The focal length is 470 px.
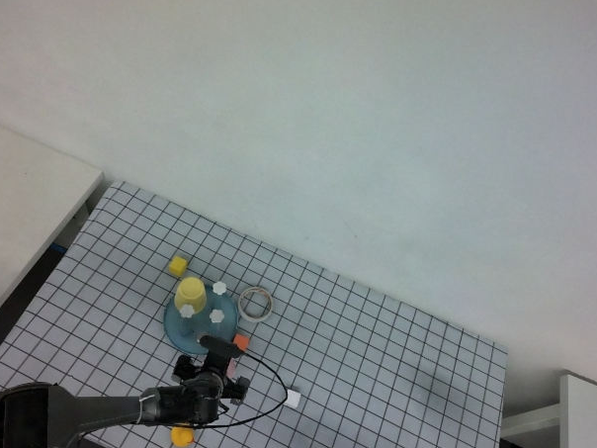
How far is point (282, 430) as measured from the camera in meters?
1.086

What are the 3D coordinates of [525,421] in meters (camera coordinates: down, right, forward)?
(0.607, 0.696, 1.451)

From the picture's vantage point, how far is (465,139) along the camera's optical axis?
81.7cm

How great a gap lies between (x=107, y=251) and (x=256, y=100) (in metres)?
0.600

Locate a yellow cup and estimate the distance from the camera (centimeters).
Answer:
[185,295], 105.6 centimeters

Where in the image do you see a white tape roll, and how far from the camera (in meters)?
(257, 288), 1.232 meters

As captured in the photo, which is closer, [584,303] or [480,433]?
[584,303]

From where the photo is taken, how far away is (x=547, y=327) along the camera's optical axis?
46.59 inches

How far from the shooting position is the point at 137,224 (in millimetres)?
1270

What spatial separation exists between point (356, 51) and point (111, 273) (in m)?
0.819

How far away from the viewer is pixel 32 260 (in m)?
1.155

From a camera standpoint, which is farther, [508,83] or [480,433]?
[480,433]

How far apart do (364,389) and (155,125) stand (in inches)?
32.09

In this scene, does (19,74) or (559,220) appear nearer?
(559,220)

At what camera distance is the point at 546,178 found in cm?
82.3

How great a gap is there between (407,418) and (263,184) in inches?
26.60

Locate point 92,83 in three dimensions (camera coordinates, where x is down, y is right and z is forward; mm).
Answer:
(-313, -460, 1041)

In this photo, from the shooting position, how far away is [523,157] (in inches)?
31.69

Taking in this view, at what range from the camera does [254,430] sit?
1.074 m
